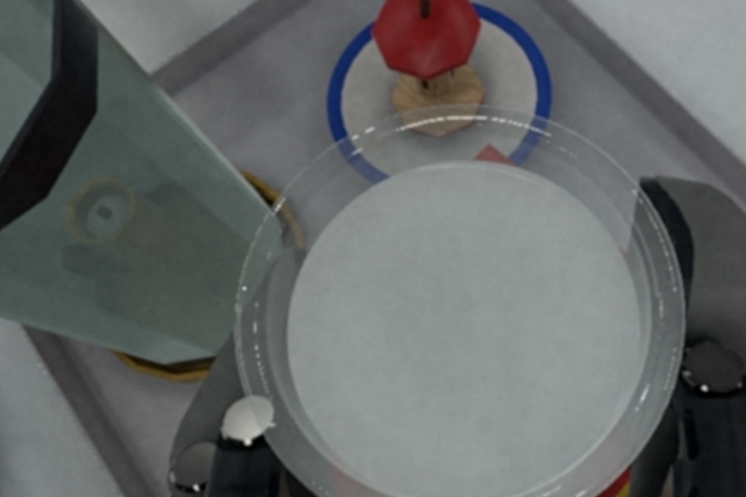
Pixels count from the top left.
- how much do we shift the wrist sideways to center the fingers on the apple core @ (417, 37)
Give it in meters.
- 0.014 m left
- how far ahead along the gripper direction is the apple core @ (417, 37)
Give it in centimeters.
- ~11.5 cm
